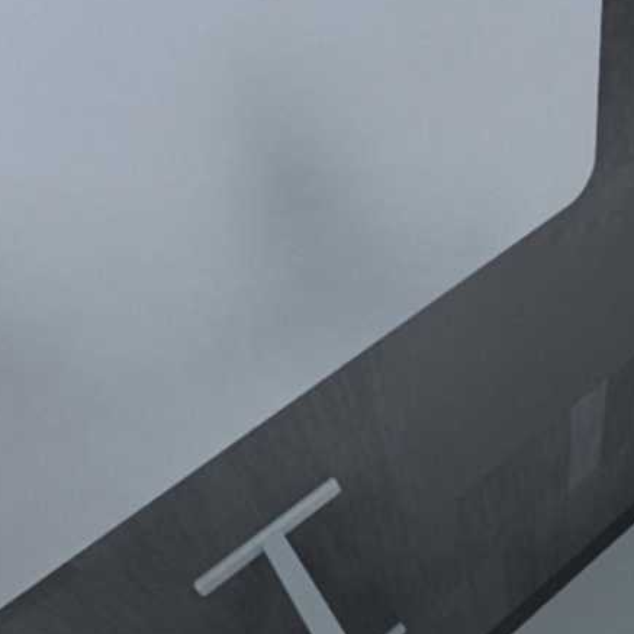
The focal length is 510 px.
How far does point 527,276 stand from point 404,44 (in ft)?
5.878

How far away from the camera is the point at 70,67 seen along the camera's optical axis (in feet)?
0.692

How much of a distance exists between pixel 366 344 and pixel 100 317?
0.707 ft

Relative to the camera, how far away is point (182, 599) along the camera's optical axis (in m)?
1.734

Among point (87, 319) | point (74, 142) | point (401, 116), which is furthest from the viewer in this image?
point (401, 116)

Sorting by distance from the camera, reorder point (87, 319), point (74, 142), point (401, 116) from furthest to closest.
point (401, 116), point (87, 319), point (74, 142)

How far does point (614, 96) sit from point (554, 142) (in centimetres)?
162.7

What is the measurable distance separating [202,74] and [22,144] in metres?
0.096

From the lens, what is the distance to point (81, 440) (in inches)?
12.26

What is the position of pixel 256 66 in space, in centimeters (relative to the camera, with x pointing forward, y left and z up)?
(26.1, 3.4, 13.6)

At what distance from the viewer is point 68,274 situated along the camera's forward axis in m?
0.257

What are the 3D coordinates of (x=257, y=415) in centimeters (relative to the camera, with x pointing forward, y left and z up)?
(39.0, 4.8, -7.3)

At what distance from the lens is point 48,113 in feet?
0.705

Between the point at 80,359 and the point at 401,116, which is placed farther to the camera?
the point at 401,116

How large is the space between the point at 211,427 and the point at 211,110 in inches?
8.65

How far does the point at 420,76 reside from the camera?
32.6 cm

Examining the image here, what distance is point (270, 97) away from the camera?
0.275 metres

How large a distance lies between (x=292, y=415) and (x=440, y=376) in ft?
2.063

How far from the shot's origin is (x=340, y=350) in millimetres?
407

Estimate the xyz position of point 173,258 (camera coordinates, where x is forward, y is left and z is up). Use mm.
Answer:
(288, 86, 34)

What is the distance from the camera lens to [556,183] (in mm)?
460
